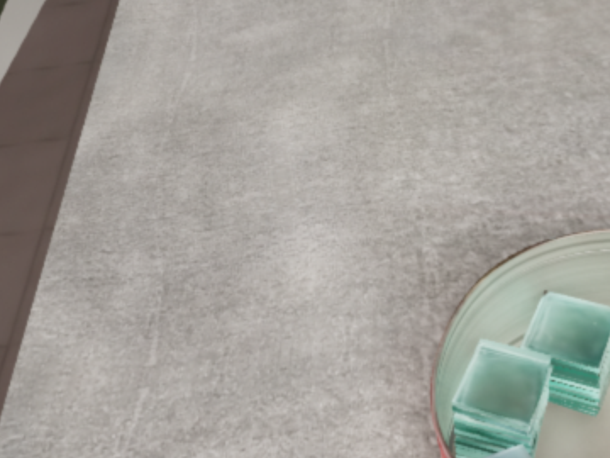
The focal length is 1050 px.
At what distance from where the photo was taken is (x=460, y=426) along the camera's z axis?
0.604 meters

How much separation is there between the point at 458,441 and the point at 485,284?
0.092 meters

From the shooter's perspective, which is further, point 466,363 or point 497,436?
point 466,363

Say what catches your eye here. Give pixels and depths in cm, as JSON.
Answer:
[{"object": "green glass square", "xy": [512, 375], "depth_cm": 60.1}]

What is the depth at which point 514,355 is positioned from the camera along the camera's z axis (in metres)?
0.611

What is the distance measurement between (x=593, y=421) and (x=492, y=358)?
0.240ft

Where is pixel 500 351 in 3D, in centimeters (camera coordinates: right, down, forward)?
(11.4, 7.2, 61.5)

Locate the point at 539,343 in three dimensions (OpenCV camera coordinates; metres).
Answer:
(0.137, 0.067, 0.615)

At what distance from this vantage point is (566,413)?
63.1 centimetres

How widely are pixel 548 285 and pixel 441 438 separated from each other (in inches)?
6.15

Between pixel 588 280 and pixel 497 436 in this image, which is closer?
pixel 497 436

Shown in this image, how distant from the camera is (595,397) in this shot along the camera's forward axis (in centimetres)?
61.6

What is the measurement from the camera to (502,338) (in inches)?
25.87

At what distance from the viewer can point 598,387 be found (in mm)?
610

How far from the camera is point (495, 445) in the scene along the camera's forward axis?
60.1 centimetres

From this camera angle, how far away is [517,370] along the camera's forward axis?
603 mm

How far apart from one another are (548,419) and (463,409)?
6.8cm
